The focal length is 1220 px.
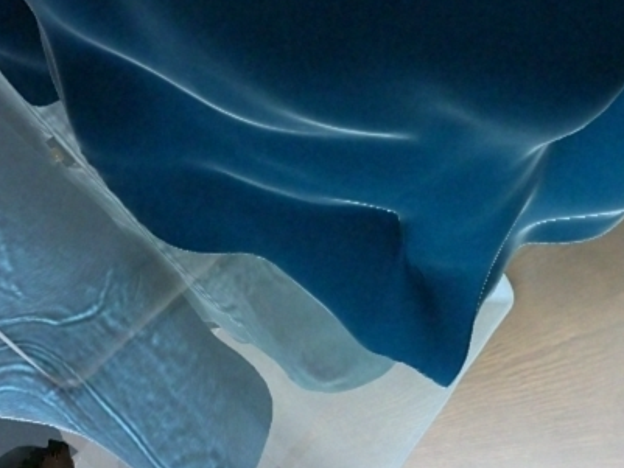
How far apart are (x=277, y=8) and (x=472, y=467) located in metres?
0.460

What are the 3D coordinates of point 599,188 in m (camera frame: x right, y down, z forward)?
(0.037, -0.006, 0.155)

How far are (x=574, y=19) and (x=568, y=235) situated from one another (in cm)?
9.9

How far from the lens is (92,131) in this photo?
154 millimetres

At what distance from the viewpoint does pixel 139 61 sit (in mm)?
140

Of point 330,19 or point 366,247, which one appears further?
point 366,247

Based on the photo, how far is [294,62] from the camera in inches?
4.36

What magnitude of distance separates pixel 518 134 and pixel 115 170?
61mm

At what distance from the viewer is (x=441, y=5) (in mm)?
99

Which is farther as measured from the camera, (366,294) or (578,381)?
(578,381)

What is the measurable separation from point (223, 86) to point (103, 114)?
0.098ft

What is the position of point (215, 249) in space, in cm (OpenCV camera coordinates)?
(-1.3, 0.2, 16.9)

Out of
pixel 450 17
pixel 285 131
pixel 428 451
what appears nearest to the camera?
pixel 450 17

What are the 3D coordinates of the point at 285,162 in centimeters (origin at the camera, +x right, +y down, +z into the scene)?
(-0.3, -0.8, 14.3)

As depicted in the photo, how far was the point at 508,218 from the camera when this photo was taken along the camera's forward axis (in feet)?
0.496

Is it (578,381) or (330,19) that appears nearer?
(330,19)

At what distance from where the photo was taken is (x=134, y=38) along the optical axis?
135 millimetres

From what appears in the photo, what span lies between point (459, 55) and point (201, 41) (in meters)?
0.028

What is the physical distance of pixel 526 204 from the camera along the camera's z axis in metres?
0.156

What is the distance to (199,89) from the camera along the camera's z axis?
0.434 feet

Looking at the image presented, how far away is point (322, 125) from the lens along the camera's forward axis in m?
0.125

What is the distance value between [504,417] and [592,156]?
0.301 metres

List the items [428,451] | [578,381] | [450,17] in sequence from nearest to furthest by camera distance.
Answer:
1. [450,17]
2. [578,381]
3. [428,451]
